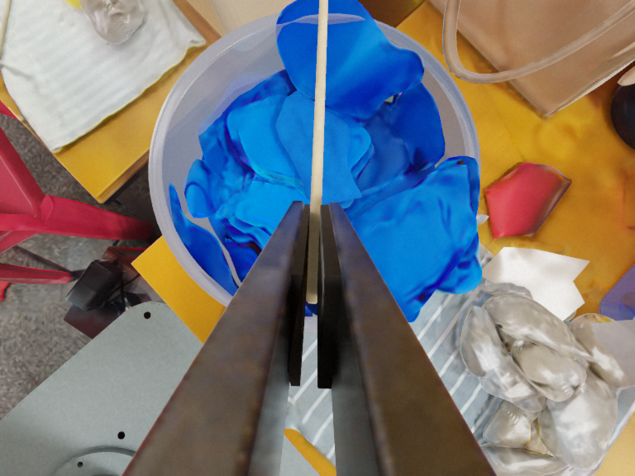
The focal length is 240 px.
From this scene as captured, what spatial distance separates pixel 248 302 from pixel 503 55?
1.236ft

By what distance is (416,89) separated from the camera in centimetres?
18.3

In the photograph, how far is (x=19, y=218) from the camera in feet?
1.51

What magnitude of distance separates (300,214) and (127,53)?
0.43 metres

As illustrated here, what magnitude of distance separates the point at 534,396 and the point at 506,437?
0.168ft

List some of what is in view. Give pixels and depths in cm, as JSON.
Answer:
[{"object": "translucent plastic bowl", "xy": [180, 126], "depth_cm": 18.1}, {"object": "white cloth", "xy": [70, 66], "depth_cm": 32.5}, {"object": "white flat sheet", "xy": [558, 287], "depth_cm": 23.7}]

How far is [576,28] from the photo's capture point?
200 millimetres

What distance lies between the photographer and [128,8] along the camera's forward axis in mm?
306

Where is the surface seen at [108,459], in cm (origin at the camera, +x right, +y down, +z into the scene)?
(-34.1, 36.1, 39.1)

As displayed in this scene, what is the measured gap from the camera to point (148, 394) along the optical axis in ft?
1.34

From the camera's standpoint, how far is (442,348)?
9.97 inches

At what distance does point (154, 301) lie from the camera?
1.407ft

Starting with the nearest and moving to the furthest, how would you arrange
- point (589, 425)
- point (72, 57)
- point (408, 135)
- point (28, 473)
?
point (408, 135) < point (589, 425) < point (72, 57) < point (28, 473)

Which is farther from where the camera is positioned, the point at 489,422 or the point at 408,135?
the point at 489,422

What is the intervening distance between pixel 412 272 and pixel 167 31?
44.4cm

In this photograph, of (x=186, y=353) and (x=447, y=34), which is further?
(x=186, y=353)

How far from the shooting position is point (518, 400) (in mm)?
221

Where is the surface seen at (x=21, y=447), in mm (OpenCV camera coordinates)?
(-494, 350, 400)
